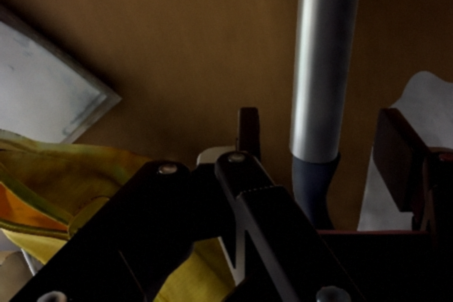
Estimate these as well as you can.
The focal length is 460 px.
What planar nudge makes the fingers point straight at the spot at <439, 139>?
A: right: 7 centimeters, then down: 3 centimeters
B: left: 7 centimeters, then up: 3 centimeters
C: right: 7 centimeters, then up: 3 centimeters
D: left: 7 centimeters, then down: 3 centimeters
A: right: 7 centimeters, then down: 3 centimeters
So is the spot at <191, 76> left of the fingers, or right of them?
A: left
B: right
A: left
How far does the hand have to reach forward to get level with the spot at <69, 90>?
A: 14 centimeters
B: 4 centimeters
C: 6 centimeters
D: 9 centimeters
C: 6 centimeters
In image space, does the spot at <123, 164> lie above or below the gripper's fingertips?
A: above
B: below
B: below
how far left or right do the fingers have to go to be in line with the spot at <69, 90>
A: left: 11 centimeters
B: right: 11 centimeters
A: left: 11 centimeters
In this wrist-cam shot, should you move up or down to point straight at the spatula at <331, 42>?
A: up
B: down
A: up
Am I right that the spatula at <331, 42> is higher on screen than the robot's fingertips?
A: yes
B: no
A: yes
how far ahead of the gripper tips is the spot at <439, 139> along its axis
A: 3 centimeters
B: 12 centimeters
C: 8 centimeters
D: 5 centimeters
D: 5 centimeters
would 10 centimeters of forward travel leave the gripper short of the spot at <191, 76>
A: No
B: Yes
A: No
